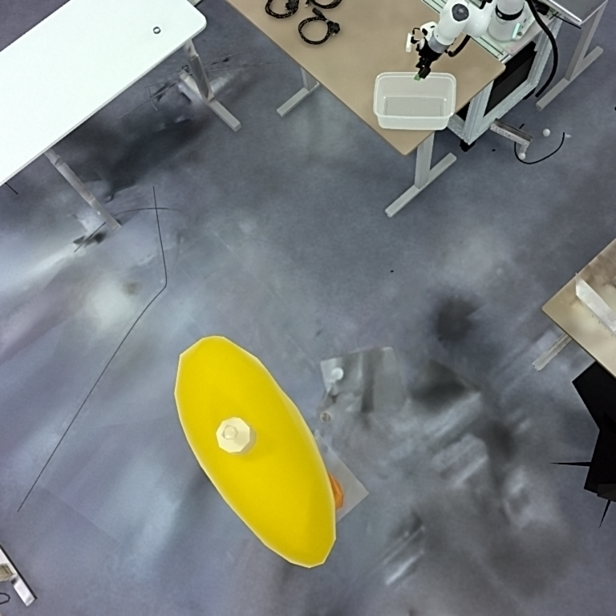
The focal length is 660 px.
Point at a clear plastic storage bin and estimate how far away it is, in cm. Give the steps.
Position in the image: (406, 111)
Edges: (373, 101), (455, 101)
Size in pixels = 455 − 373 = 82 px
Real size ≈ 33.0 cm
Depth = focal length × real size ÷ size in pixels = 660 × 33.0 ÷ 82 = 265.6 cm
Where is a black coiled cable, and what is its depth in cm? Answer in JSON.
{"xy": [335, 25], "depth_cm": 294.9}
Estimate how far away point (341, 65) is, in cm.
291.9
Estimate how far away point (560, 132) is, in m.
3.685
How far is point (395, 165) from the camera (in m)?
3.723
